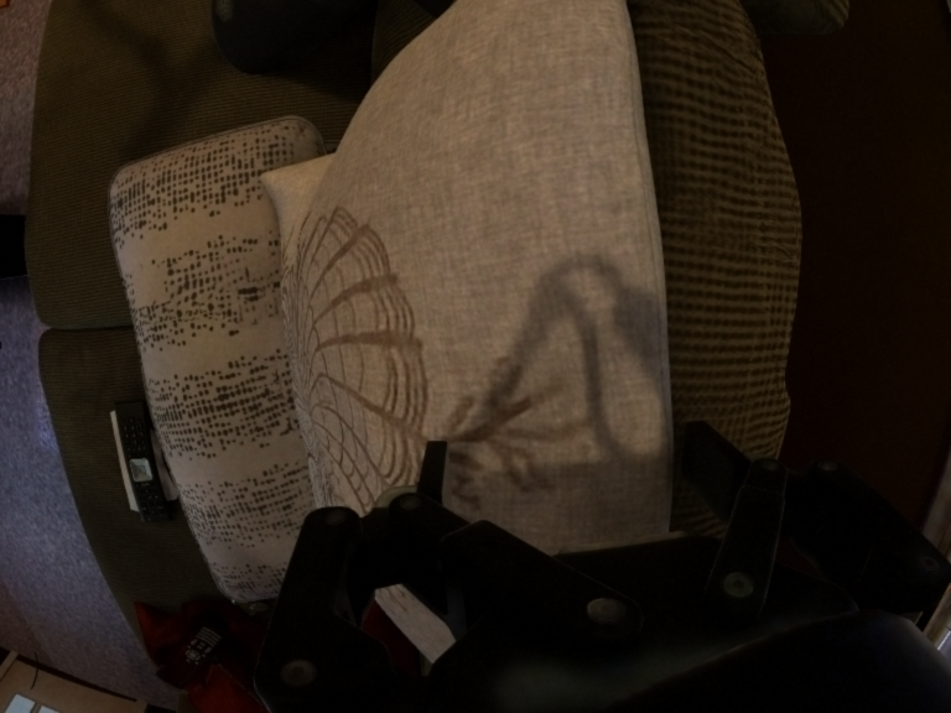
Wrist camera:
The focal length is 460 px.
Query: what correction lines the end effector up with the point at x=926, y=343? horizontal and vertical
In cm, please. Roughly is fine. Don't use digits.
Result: right forty-one centimetres, up one centimetre
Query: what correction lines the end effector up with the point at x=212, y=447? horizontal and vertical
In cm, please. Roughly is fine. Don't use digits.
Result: left thirty centimetres, down twelve centimetres
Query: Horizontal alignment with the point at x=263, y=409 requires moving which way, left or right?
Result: left
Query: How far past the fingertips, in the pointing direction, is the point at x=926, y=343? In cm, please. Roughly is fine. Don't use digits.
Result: thirteen centimetres
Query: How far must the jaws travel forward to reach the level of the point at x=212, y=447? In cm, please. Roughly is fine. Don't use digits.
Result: twenty-two centimetres
